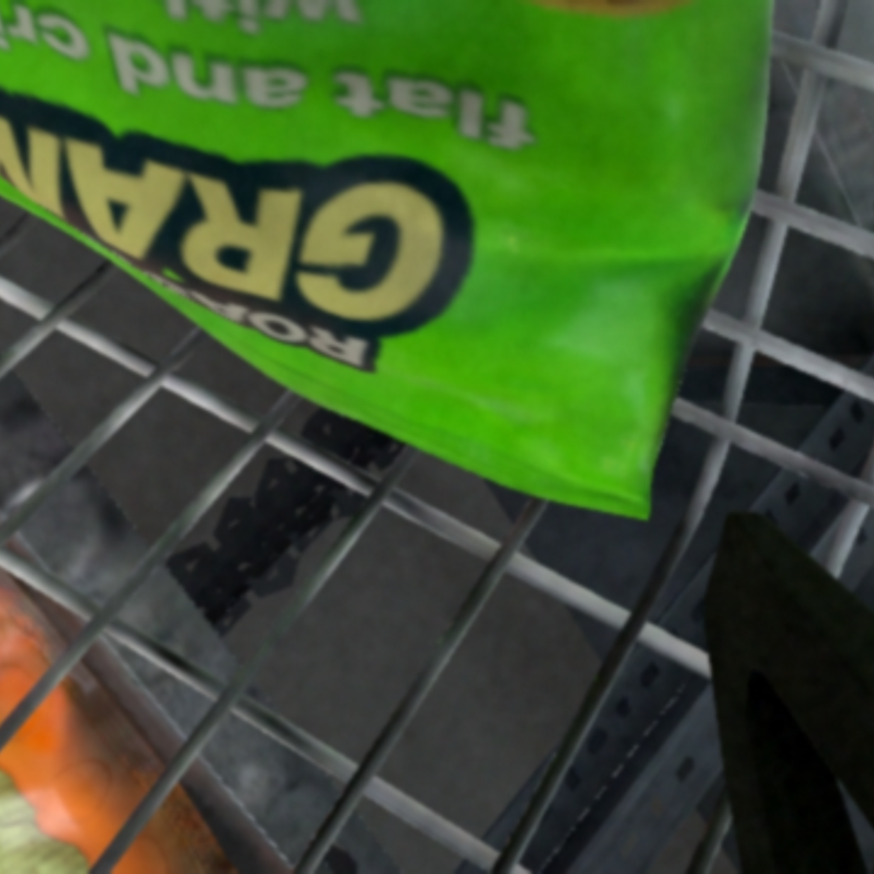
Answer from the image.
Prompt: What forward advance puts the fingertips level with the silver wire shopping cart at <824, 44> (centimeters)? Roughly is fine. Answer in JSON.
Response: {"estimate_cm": 6}

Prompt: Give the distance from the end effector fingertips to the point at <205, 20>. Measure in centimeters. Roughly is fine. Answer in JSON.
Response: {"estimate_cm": 6}

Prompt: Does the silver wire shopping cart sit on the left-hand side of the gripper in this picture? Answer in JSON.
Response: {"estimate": false}

